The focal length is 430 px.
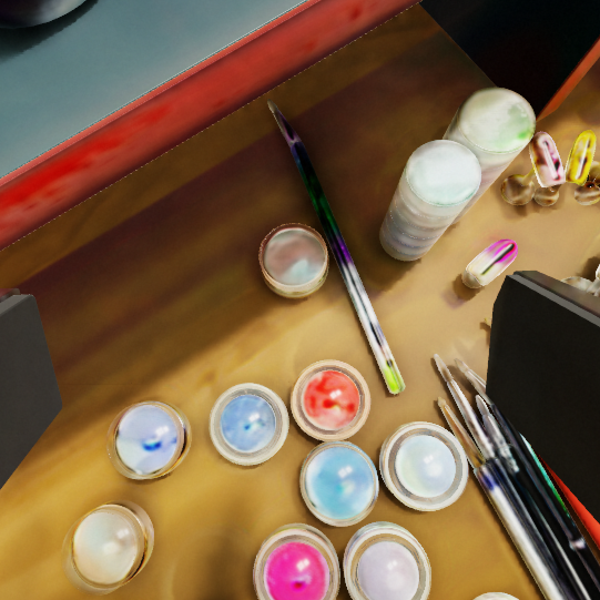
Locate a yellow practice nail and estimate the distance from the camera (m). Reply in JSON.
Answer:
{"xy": [575, 173], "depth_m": 0.221}

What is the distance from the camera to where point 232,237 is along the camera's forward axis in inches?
9.54

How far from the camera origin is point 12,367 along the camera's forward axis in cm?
6.3

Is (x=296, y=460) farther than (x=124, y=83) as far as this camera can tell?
Yes

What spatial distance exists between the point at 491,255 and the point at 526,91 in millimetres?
106

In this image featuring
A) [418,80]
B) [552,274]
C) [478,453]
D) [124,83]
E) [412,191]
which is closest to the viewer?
[124,83]

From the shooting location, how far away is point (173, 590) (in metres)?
0.20

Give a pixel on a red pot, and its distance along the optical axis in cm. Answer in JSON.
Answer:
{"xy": [321, 405], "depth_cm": 20.0}

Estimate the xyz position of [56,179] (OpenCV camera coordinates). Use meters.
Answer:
(-0.045, -0.022, 0.078)

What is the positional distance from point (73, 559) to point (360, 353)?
0.547ft

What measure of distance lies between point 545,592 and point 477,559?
0.094 feet

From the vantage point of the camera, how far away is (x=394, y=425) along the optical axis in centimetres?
21.3

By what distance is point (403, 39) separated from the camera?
0.27m

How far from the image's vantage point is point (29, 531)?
205 mm

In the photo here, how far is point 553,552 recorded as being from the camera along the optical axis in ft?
0.62

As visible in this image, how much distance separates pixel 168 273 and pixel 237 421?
94 millimetres

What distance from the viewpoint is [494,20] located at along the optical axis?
9.36 inches

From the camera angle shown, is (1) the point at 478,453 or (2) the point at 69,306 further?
(2) the point at 69,306

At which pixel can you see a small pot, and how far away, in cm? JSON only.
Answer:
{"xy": [280, 256], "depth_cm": 21.9}

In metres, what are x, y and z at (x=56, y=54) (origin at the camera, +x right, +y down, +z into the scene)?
(-0.044, -0.045, 0.078)
